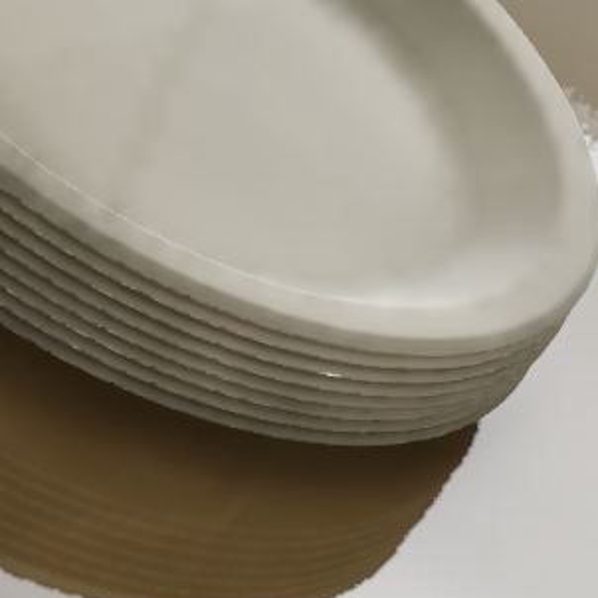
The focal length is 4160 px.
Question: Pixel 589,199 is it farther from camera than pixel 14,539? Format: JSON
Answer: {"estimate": true}

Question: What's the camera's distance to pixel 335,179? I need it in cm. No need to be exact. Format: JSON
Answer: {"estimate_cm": 98}

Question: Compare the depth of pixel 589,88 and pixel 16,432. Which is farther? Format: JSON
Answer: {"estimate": "pixel 589,88"}

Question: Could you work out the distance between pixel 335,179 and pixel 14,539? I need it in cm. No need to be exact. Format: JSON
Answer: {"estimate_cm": 16}

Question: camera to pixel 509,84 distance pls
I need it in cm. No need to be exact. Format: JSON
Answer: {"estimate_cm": 103}

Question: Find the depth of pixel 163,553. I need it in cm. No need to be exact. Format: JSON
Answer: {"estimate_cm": 89}

